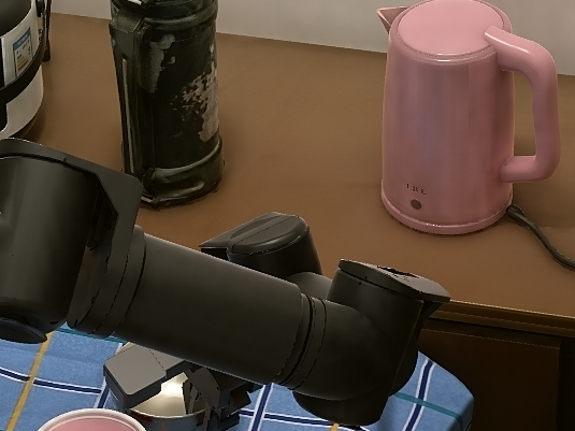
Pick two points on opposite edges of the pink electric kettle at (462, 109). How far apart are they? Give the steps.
Real size ≈ 18.8 cm
Endpoints: (382, 112), (557, 107)
Apparent size = sqrt((557 - 382)^2 + (112 - 107)^2) = 175 px
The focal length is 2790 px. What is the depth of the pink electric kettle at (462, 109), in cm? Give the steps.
Depth = focal length * real size / apparent size = 2790 * 18.8 / 175 = 299.7 cm
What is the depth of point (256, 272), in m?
2.197
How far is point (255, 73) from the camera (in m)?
3.217
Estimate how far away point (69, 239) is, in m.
2.125
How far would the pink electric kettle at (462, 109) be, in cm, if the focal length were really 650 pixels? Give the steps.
Depth = focal length * real size / apparent size = 650 * 18.8 / 175 = 69.8 cm
